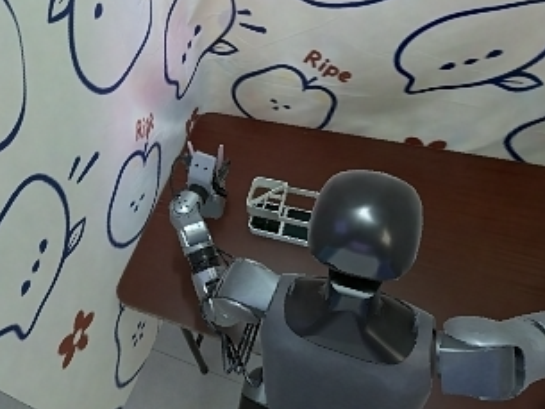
**Question:** If I drew a straight line from the point at [320, 242] to the white toothbrush holder located at [267, 224], how long would it be (metres)? Round it. Number only.
**Answer:** 0.61

**Question:** Depth to the white toothbrush holder located at [267, 224], please. Use metres. Round it. Number only.
**Answer:** 1.12

**Question:** Distance from the point at [461, 275] to the point at [218, 345] (metres)? Round it. Number only.
**Answer:** 0.93

**Question:** what depth is the point at [540, 286] at
Use metres. Round it. Number only.
**Answer:** 1.06

